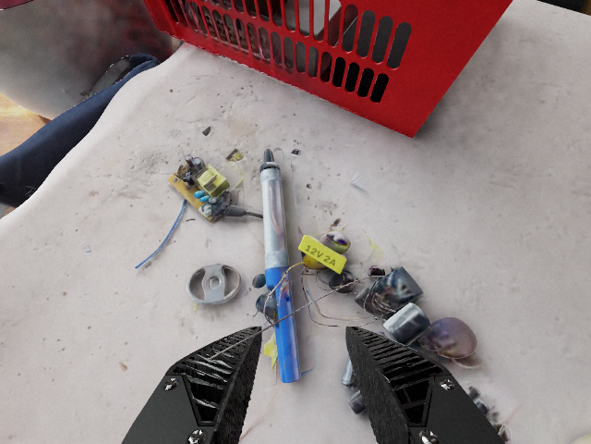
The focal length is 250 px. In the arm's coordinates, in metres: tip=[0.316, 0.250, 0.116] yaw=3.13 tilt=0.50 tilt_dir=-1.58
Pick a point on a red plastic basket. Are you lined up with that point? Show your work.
Red plastic basket: pixel (465, 28)
Spot straight below the gripper: (301, 328)
Offset right in the picture ~ 0.096 m
Offset up in the picture ~ 0.169 m
Picture right, in the arm's axes = (cos(yaw), sin(yaw)) = (cos(3.13), sin(3.13)) = (-1.000, 0.012)
Picture up, in the arm's axes = (-sin(yaw), cos(yaw)) = (-0.012, -1.000)
Move = offset right * picture right + offset up * picture up = 0.096 * (-1.000, 0.012) + 0.169 * (-0.012, -1.000) = (-0.098, -0.168) m
New position = tip + move = (0.316, 0.250) + (-0.098, -0.168) = (0.218, 0.082) m
Distance to move = sqrt((-0.098)**2 + (-0.168)**2) = 0.194 m
Lined up (within 0.02 m)? 0.194 >= 0.02, so no
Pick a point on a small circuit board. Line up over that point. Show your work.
Small circuit board: pixel (215, 200)
Spot straight below the gripper: (301, 328)
Offset right in the picture ~ -0.070 m
Offset up in the picture ~ 0.096 m
Picture right, in the arm's axes = (cos(yaw), sin(yaw)) = (cos(3.13), sin(3.13)) = (-1.000, 0.012)
Picture up, in the arm's axes = (-sin(yaw), cos(yaw)) = (-0.012, -1.000)
Move = offset right * picture right + offset up * picture up = -0.070 * (-1.000, 0.012) + 0.096 * (-0.012, -1.000) = (0.069, -0.097) m
New position = tip + move = (0.316, 0.250) + (0.069, -0.097) = (0.385, 0.153) m
Distance to move = sqrt(0.069**2 + (-0.097)**2) = 0.119 m
Lined up to begin with (within 0.02 m)? 0.119 >= 0.02, so no
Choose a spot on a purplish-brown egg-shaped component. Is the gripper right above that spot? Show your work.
Purplish-brown egg-shaped component: pixel (450, 332)
Spot straight below the gripper: (301, 328)
Offset right in the picture ~ 0.100 m
Offset up in the picture ~ -0.002 m
Picture right, in the arm's axes = (cos(yaw), sin(yaw)) = (cos(3.13), sin(3.13)) = (-1.000, 0.012)
Picture up, in the arm's axes = (-sin(yaw), cos(yaw)) = (-0.012, -1.000)
Move = offset right * picture right + offset up * picture up = 0.100 * (-1.000, 0.012) + (-0.002) * (-0.012, -1.000) = (-0.100, 0.003) m
New position = tip + move = (0.316, 0.250) + (-0.100, 0.003) = (0.216, 0.253) m
Distance to move = sqrt((-0.100)**2 + 0.003**2) = 0.100 m
Lined up (within 0.02 m)? 0.100 >= 0.02, so no
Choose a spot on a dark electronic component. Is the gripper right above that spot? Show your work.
Dark electronic component: pixel (387, 297)
Spot straight below the gripper: (301, 328)
Offset right in the picture ~ 0.060 m
Offset up in the picture ~ 0.021 m
Picture right, in the arm's axes = (cos(yaw), sin(yaw)) = (cos(3.13), sin(3.13)) = (-1.000, 0.012)
Picture up, in the arm's axes = (-sin(yaw), cos(yaw)) = (-0.012, -1.000)
Move = offset right * picture right + offset up * picture up = 0.060 * (-1.000, 0.012) + 0.021 * (-0.012, -1.000) = (-0.060, -0.020) m
New position = tip + move = (0.316, 0.250) + (-0.060, -0.020) = (0.256, 0.230) m
Distance to move = sqrt((-0.060)**2 + (-0.020)**2) = 0.063 m
Lined up (within 0.02 m)? 0.063 >= 0.02, so no
